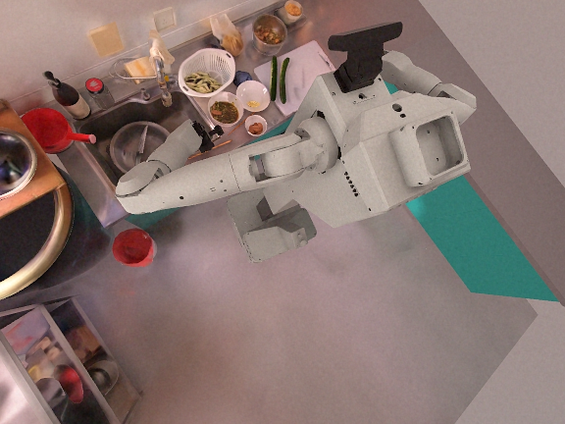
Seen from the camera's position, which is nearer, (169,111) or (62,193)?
(62,193)

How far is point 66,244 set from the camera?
1006 millimetres

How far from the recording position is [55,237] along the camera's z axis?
36.68 inches

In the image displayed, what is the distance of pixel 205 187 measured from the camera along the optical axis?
661 mm

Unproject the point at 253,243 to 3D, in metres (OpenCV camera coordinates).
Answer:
(-0.192, 0.208, 1.678)

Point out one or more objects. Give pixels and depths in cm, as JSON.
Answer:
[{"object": "bag", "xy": [222, 26], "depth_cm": 127.2}, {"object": "white cutting board", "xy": [311, 64], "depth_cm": 155.3}, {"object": "white colander", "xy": [213, 64], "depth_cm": 136.3}, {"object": "sauce bottle", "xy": [76, 104], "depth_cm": 105.6}]

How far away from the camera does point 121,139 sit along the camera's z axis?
134.3 centimetres

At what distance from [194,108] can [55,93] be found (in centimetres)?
58.2

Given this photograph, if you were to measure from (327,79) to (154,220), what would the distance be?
4.778 ft

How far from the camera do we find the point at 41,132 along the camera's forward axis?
43.09 inches

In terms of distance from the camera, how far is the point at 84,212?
3.680 feet

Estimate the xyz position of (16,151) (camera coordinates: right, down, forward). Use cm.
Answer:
(-97.0, -21.9, 87.9)

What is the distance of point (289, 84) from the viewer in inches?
58.52

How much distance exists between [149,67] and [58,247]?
0.87 m

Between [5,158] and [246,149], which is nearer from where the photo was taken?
[246,149]

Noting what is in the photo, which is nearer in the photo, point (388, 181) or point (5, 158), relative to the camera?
point (388, 181)

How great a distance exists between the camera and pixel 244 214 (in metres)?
1.82

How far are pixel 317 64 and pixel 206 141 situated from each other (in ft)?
2.89
